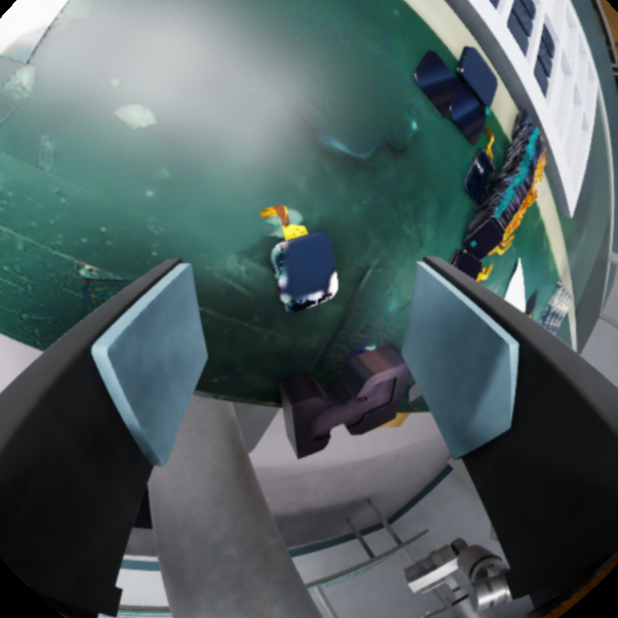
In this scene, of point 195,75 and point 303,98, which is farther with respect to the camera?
point 303,98

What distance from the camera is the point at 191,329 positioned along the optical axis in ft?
0.214

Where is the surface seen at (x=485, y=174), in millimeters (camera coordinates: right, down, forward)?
(152, -112, 191)

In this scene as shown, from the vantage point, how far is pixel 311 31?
9.9cm

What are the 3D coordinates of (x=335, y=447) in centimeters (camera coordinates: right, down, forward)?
(17.4, 92.2, 173.4)

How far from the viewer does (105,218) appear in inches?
4.27

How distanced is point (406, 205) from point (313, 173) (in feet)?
0.239

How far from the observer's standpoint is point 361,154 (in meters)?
0.146

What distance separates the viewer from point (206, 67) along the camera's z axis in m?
0.093

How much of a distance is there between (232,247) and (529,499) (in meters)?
0.151

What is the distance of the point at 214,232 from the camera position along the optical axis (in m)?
0.136

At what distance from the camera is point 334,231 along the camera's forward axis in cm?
16.4

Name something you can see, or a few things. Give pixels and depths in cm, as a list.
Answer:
- black screen [483,247]: 22.2 cm
- dark cover glass [430,77]: 13.3 cm

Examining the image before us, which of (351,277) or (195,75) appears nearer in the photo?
(195,75)

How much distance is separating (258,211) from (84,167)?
0.095m

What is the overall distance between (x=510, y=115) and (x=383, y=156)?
173mm

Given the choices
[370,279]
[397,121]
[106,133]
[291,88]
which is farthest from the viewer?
[370,279]

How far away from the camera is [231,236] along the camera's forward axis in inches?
5.54
